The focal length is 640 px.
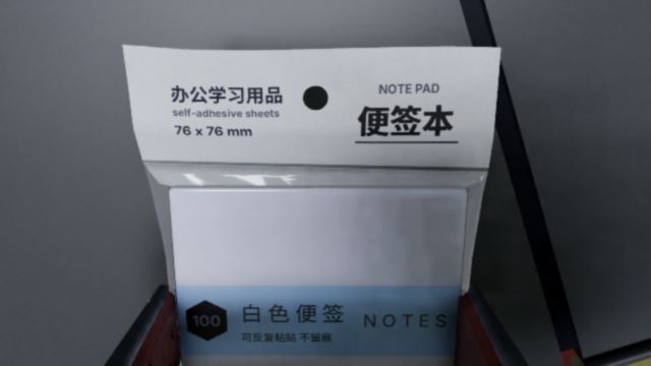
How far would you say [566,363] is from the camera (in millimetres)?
1245

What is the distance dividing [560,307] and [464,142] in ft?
0.450

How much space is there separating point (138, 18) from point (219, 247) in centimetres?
10.3

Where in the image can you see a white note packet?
[361, 211]

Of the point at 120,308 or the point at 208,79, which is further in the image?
the point at 120,308

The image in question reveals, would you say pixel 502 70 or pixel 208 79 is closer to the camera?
pixel 208 79

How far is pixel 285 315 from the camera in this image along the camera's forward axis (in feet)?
0.577

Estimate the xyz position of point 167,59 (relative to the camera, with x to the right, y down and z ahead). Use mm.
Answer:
(-37, -29, 150)

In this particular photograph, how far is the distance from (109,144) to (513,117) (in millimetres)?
154

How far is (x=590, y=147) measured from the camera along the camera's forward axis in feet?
0.798

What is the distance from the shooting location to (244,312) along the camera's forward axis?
6.91 inches

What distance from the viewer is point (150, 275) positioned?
0.846 ft

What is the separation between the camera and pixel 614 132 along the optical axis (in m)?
0.242

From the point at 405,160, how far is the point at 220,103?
0.049 m

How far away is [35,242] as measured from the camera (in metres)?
0.254

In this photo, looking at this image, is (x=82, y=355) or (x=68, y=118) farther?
(x=82, y=355)

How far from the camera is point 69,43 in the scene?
9.11 inches

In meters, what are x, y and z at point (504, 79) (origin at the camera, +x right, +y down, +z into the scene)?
(0.067, -0.038, 0.239)
